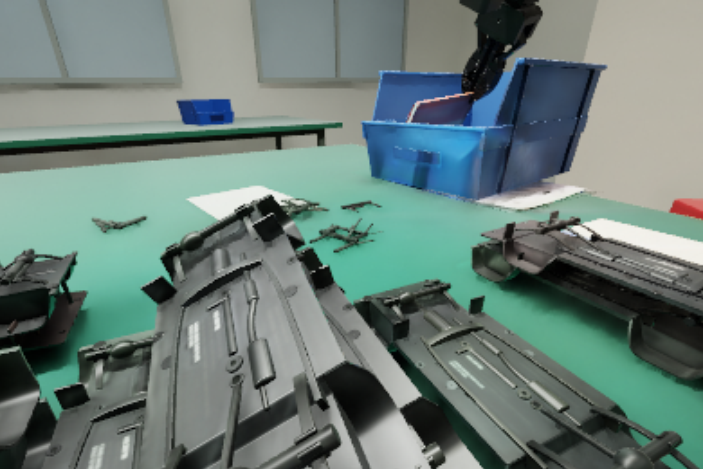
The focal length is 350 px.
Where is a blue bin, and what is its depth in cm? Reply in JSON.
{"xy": [514, 148], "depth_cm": 53.9}
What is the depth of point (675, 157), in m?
1.566
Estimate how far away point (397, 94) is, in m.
0.679
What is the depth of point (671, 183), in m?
1.595
